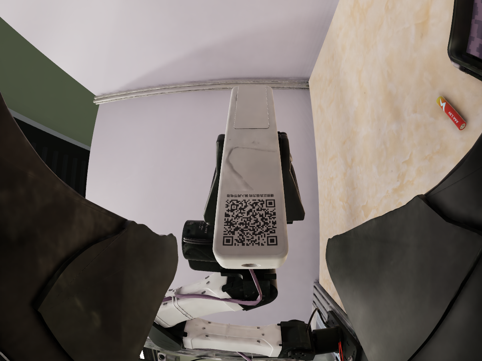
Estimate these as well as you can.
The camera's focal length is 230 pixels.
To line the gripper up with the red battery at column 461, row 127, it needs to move 7.5 inches right.
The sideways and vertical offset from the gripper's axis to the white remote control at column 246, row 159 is 0.1 inches left and 0.7 inches up.
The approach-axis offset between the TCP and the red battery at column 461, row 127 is 2.8 inches.
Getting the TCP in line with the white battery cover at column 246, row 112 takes 0.2 inches left and 1.7 inches up.
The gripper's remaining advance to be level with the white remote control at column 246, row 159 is 2.0 inches.
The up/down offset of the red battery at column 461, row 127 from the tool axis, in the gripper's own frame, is 1.8 inches up.
